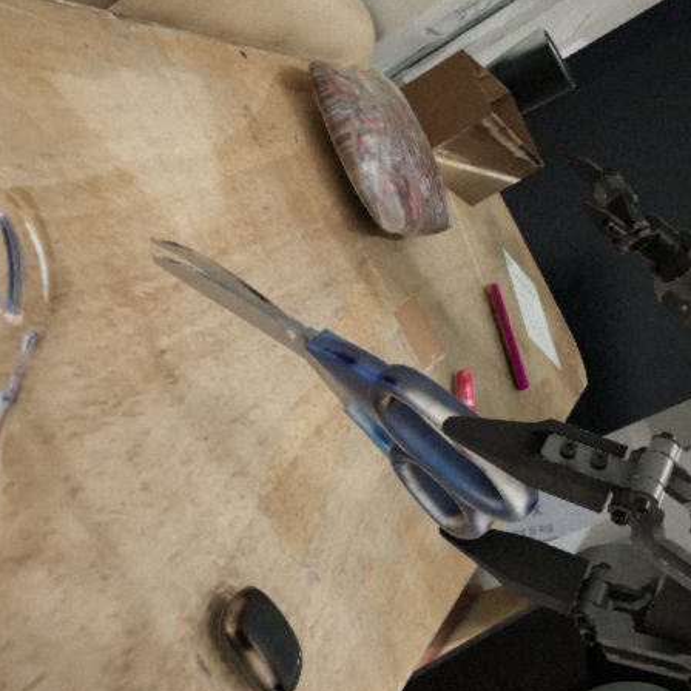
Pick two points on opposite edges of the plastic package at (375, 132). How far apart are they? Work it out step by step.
Real size ≈ 16.7 cm
Opposite edges: (347, 68), (422, 237)
Size in pixels = √((422 - 347)² + (237 - 68)²) = 185 px
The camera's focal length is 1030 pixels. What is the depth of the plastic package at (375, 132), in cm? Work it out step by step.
Distance = focal length · real size / size in pixels = 1030 · 16.7 / 185 = 93.0 cm
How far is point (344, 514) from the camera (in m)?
0.64
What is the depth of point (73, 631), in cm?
40.0
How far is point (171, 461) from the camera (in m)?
0.51
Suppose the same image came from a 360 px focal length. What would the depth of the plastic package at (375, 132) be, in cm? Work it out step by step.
Distance = focal length · real size / size in pixels = 360 · 16.7 / 185 = 32.5 cm
